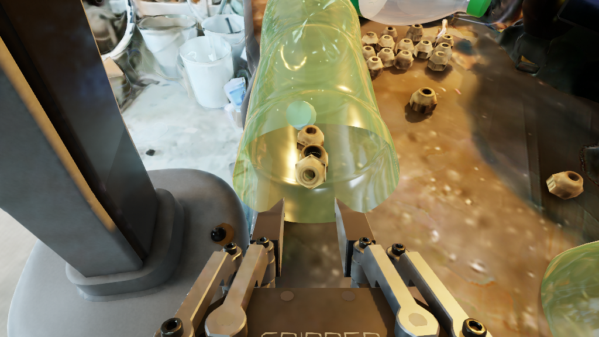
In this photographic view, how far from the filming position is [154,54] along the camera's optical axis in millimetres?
1526

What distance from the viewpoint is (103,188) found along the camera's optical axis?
472mm

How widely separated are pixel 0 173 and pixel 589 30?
680 mm

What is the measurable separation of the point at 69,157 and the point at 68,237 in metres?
0.200

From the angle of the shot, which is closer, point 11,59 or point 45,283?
point 11,59

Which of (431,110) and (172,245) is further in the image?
(172,245)

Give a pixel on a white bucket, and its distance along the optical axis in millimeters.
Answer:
[201, 72], 1333 millimeters

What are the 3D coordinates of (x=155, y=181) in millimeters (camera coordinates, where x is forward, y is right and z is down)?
(891, -423, 39)

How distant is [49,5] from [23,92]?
10.3 centimetres

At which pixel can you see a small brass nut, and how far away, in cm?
[571, 182], 23.9 cm

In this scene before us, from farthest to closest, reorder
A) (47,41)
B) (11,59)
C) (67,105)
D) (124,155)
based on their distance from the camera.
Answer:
(124,155), (67,105), (47,41), (11,59)

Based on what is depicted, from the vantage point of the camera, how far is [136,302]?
2.217 feet

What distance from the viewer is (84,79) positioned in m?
0.406

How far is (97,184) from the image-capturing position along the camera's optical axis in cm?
45.8

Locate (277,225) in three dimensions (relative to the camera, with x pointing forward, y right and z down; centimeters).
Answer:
(14.4, -1.0, 2.7)

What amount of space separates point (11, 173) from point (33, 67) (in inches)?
6.20

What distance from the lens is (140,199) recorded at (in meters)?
0.629

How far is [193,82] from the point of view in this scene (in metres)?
1.404

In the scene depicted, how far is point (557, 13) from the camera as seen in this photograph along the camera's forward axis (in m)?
0.319
